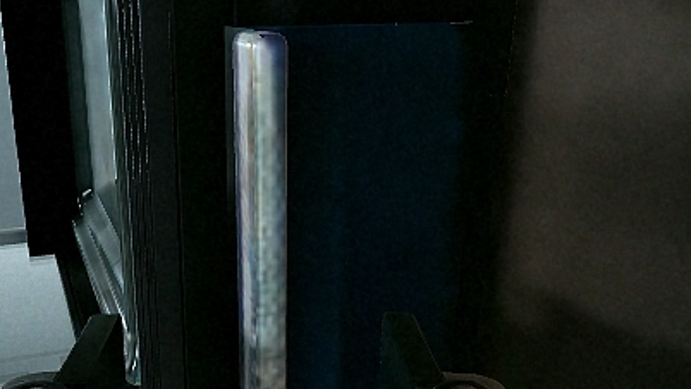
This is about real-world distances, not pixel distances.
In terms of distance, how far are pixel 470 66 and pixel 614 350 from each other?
90mm

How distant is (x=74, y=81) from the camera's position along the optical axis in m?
0.441

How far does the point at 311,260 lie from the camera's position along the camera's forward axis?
0.182 m

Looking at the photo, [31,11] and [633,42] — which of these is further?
[31,11]

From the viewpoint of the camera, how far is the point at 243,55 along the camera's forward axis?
0.491 ft

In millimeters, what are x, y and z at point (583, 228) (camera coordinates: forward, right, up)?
(213, 68, -10)

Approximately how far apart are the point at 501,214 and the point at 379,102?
3.14 inches

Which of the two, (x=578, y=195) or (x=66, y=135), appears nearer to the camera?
(x=578, y=195)

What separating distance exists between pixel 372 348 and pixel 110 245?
214mm

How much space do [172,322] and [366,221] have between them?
0.200 feet

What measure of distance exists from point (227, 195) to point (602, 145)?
104 mm

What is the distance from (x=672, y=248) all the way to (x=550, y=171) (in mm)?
46

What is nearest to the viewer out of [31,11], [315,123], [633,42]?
[315,123]

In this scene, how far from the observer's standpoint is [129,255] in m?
0.246

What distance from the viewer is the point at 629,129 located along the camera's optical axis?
196 millimetres

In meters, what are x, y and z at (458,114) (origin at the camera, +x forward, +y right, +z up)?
(0.208, 0.031, 0.022)

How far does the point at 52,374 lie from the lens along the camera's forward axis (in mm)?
126

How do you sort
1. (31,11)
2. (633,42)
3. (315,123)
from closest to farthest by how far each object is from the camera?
(315,123) < (633,42) < (31,11)

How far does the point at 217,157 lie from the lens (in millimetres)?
182

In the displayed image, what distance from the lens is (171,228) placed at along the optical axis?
7.18 inches

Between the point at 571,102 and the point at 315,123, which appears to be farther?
the point at 571,102

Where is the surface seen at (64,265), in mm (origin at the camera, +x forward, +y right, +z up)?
(457, -193, -49)

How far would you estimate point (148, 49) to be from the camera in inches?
6.65
